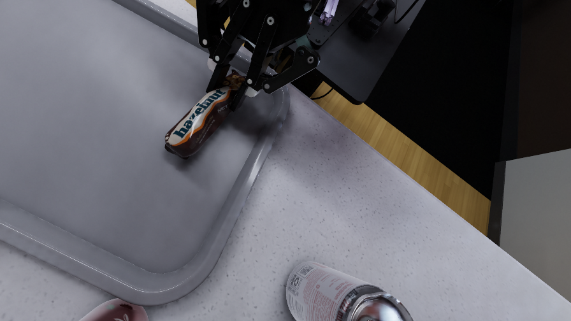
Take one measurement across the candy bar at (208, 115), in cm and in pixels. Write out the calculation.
Physical size ≈ 3.7 cm
Edge pixels: (196, 103), (219, 126)
Size in the image = √((219 − 196)² + (126 − 103)²) = 33 px
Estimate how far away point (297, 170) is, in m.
0.26
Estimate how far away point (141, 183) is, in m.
0.21
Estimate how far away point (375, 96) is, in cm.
161.2
